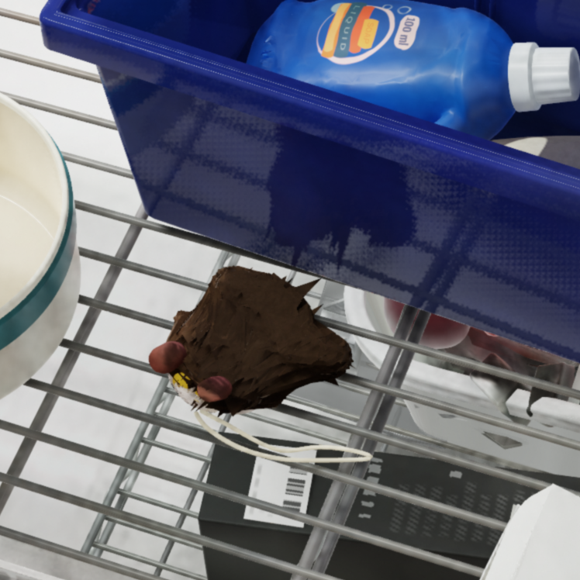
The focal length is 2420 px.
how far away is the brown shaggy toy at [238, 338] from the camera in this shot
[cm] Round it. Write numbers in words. eighty-six centimetres
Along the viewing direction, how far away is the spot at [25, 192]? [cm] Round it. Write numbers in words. ninety-four centimetres
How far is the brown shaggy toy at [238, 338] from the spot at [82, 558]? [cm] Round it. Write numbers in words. ten centimetres
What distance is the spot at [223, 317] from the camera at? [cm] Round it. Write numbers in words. eighty-six centimetres
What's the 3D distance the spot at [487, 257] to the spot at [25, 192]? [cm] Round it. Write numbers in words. twenty centimetres
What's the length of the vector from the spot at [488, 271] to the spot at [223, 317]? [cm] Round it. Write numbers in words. ten centimetres
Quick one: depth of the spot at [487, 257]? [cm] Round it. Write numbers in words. eighty-five centimetres
